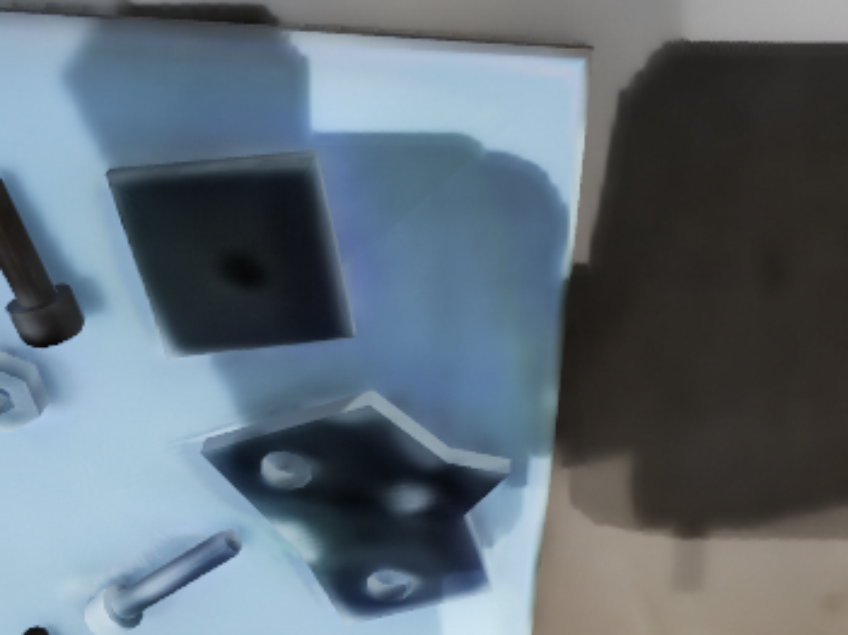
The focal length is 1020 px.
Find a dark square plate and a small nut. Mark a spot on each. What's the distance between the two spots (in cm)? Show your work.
Dark square plate: pixel (204, 225), depth ~ 10.2 cm
Small nut: pixel (10, 409), depth ~ 11.7 cm
Gap across the image ~ 3.3 cm
Depth gap = 11.7 - 10.2 = 1.5 cm
Straight-line distance = sqrt(gap across the image**2 + depth gap**2) = sqrt(3.3**2 + 1.5**2) = 3.6 cm
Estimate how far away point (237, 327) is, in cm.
11.0
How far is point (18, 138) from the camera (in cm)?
9.8
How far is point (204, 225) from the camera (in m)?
0.101
